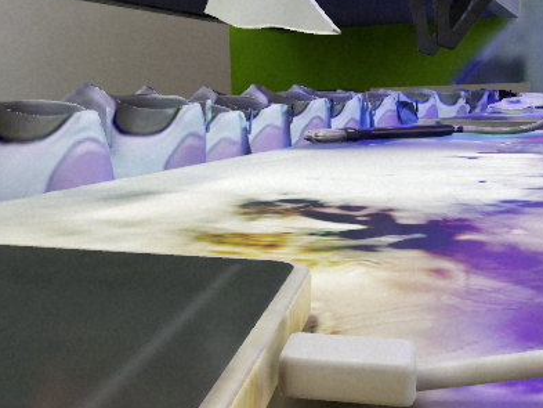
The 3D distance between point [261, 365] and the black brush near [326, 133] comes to 50.4cm.
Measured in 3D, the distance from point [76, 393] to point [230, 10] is 16.0cm.
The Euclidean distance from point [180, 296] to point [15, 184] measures 38.3cm.
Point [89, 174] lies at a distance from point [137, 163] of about 9.9cm.
